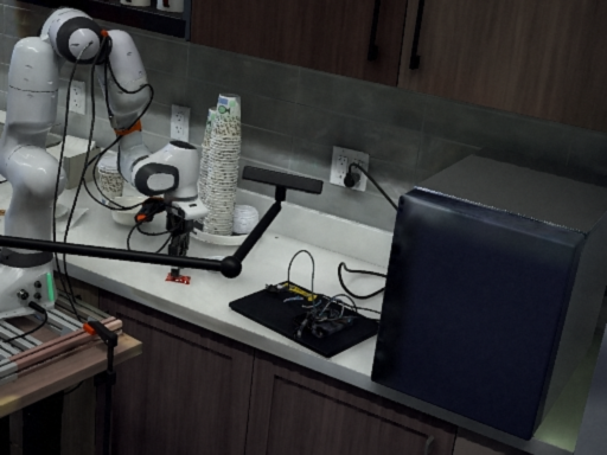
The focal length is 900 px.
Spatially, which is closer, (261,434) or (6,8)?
(261,434)

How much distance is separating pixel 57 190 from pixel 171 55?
0.983m

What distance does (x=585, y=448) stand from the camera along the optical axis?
1772 millimetres

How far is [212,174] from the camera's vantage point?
102.36 inches

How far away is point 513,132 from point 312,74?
612 mm

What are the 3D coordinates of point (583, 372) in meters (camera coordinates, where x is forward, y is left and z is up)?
(2.161, -0.672, -0.348)

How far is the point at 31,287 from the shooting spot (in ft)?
7.049

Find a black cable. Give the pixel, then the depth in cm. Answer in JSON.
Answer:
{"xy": [351, 177], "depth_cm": 256.3}

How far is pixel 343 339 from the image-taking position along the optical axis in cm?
215.2

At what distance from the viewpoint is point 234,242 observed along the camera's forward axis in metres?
2.647

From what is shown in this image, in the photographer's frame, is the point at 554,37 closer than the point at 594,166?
Yes

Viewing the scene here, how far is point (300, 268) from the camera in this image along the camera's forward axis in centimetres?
256.5

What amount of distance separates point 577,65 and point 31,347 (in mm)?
1329

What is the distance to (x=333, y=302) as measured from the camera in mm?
2334

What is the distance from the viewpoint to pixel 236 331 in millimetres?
2202

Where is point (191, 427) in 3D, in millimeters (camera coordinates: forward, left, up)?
(2406, 299, -533)

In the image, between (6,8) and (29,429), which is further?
(6,8)

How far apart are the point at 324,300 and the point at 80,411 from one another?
82.3cm
